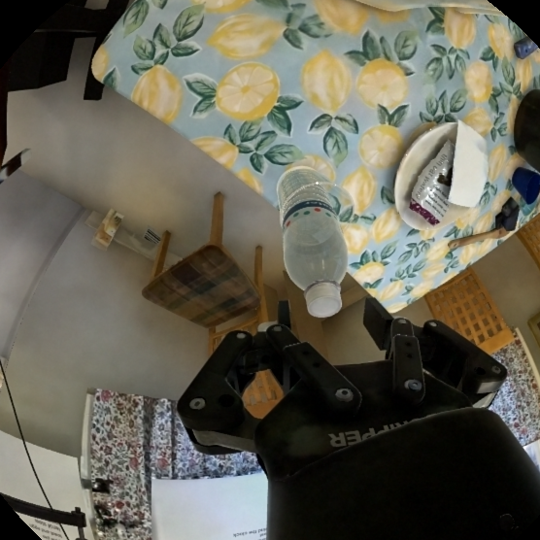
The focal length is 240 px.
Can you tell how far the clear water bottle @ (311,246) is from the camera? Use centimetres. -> I'd say 20.3 cm.
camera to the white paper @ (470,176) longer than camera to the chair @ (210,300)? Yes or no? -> no
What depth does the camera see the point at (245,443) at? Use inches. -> 2.6 in.
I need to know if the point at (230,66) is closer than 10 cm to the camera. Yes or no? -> no
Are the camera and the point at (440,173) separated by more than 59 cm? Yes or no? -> no
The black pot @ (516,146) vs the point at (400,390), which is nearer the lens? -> The point at (400,390), it seems.
